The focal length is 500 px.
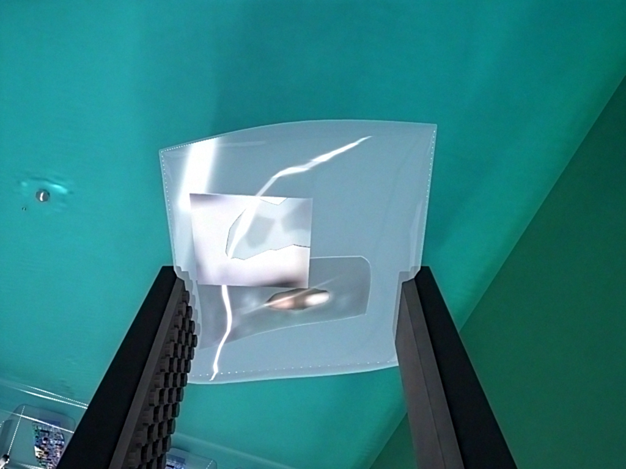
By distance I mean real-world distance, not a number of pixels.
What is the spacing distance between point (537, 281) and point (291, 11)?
10.8cm

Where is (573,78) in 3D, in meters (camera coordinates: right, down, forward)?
(0.061, -0.037, 0.118)

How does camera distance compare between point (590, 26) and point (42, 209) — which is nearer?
point (590, 26)

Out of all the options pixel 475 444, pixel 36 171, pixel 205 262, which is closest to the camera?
pixel 475 444

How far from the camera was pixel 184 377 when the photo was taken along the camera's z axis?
11.4 centimetres

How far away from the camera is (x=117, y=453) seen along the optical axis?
0.081 metres

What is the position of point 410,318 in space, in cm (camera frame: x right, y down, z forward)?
(2.1, 1.8, 10.7)

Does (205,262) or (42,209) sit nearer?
(205,262)

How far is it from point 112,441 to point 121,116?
0.077m

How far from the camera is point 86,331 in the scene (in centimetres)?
16.5

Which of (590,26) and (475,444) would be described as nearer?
(475,444)

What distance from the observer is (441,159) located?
130 millimetres

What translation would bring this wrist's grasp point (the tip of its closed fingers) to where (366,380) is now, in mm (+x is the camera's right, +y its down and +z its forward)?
(23, 36, 48)

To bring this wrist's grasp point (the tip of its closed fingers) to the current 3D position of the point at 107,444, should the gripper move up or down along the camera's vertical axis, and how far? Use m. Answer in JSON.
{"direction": "down", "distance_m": 0.019}

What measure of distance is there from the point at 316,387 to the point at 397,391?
2.9 centimetres

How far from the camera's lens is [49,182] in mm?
134

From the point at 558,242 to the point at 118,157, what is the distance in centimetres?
12.5

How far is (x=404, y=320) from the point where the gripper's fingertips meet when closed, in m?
0.030

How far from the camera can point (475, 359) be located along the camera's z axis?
0.571 ft

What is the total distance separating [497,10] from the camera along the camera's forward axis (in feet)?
0.360

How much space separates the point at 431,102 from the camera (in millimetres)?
121

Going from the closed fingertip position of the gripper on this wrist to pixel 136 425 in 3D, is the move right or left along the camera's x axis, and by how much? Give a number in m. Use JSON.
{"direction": "left", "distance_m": 0.026}

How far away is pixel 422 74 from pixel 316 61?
25mm

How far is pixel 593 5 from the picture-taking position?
0.109 metres

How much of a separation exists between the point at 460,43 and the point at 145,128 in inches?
3.08

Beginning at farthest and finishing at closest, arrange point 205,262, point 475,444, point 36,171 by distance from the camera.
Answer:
point 36,171 → point 205,262 → point 475,444

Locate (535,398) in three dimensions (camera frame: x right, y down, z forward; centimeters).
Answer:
(8.2, 6.1, 18.5)
